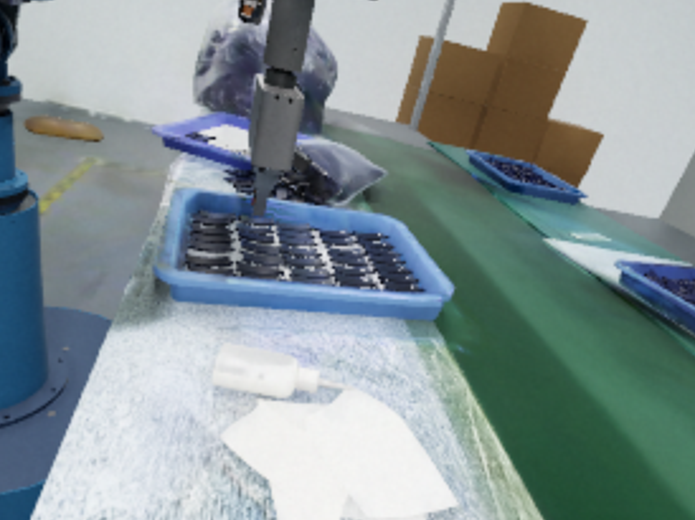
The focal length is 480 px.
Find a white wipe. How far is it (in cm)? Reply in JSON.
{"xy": [407, 483], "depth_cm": 35.0}
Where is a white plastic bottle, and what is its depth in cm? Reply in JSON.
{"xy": [252, 374], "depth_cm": 39.7}
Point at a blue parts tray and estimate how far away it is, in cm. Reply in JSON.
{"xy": [199, 295], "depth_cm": 50.2}
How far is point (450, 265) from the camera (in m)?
0.789
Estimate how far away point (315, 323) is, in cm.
52.7
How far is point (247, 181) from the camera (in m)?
0.888
